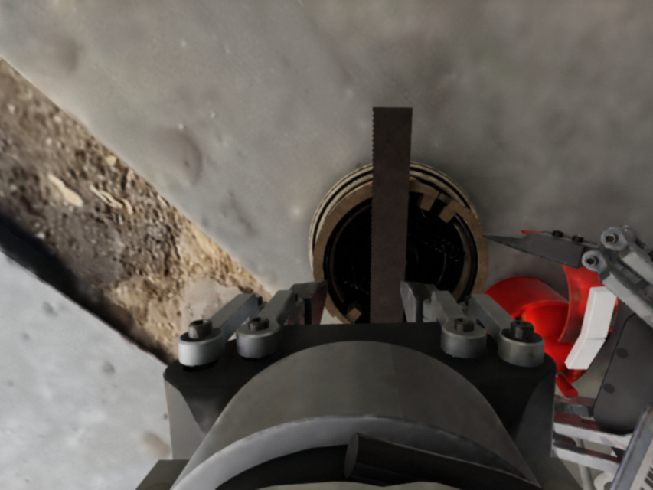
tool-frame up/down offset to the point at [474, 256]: Up by 1.0 cm
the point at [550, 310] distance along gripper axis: 6.1 cm
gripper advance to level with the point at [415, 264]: 5.6 cm
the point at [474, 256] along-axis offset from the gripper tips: 4.7 cm
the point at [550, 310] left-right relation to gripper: Right
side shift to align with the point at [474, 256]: Right by 8.0 cm
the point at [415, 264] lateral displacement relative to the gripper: Right by 3.9 cm
